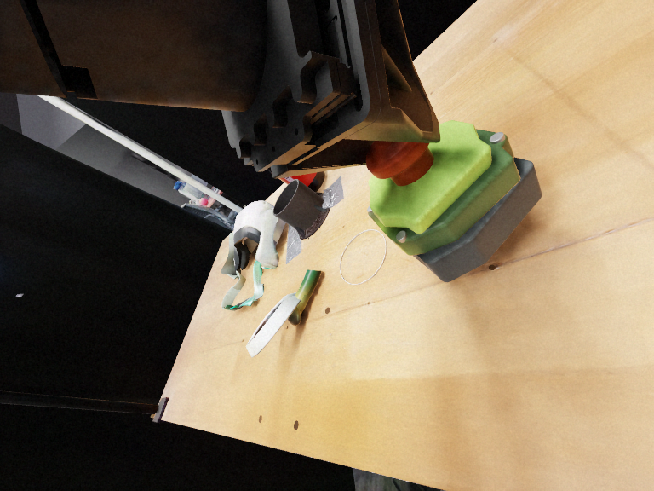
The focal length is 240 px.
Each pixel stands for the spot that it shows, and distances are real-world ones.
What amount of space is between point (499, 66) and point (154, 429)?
3.546 ft

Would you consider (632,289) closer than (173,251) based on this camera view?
Yes

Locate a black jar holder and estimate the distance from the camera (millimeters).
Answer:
(312, 205), 437 millimeters

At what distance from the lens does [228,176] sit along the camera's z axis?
3.382 feet

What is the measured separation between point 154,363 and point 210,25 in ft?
3.08

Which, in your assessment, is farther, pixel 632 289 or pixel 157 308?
pixel 157 308

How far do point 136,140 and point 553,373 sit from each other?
1129mm

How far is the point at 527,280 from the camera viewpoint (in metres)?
0.18

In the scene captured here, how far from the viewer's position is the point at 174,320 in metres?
0.82

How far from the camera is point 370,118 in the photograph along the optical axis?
8.0 cm

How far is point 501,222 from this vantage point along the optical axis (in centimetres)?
15.0

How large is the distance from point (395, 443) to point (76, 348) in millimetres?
862

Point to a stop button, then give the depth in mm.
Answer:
(433,206), 136 mm

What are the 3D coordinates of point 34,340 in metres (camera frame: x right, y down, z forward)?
(-0.728, 0.236, 0.606)

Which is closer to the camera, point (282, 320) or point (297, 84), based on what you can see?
point (297, 84)

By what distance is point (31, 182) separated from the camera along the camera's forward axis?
72.5 cm

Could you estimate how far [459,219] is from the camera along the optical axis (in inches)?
5.54

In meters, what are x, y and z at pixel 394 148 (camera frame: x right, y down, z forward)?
(0.039, -0.055, 0.140)

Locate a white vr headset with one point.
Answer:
(242,241)

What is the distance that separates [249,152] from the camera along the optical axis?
124 millimetres
